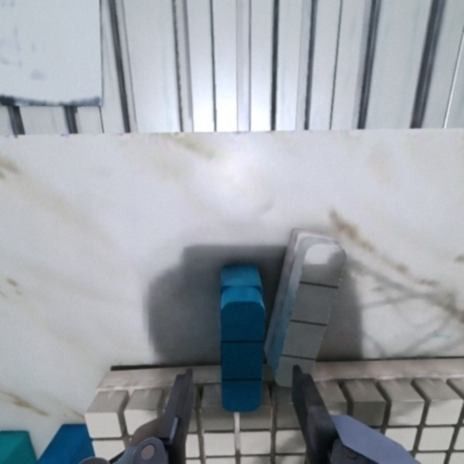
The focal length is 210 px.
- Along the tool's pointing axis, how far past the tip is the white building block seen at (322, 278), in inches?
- Roughly 1.0 in ahead of the tips.
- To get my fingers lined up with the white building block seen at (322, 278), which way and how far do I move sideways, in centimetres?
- About 5.8 cm right, I think.
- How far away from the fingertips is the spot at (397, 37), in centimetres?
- Around 26.1 cm to the spot at (397, 37).
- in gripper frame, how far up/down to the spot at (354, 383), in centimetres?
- You'd move 5.1 cm down.
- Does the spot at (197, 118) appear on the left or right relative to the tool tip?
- Confirmed: left.
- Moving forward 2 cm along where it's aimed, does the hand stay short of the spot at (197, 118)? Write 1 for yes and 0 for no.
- 1
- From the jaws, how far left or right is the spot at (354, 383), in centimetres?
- 10.5 cm right or so.
